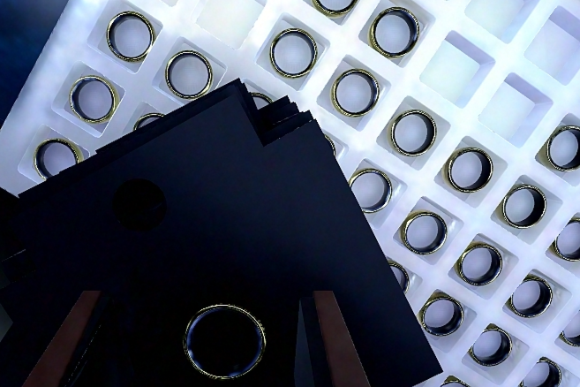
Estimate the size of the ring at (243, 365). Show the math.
Actual span: about 2.4 cm
Opposite edges: (224, 294), (224, 380)
Span in pixels = 380 - 294 = 86 px
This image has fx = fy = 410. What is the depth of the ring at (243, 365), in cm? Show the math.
Distance = focal length * actual span / span in pixels = 410 * 2.4 / 86 = 11.4 cm
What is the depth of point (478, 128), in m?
0.203
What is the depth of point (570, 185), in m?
0.208
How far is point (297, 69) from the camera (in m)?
0.210
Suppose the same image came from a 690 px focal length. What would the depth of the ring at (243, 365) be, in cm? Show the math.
Distance = focal length * actual span / span in pixels = 690 * 2.4 / 86 = 19.3 cm
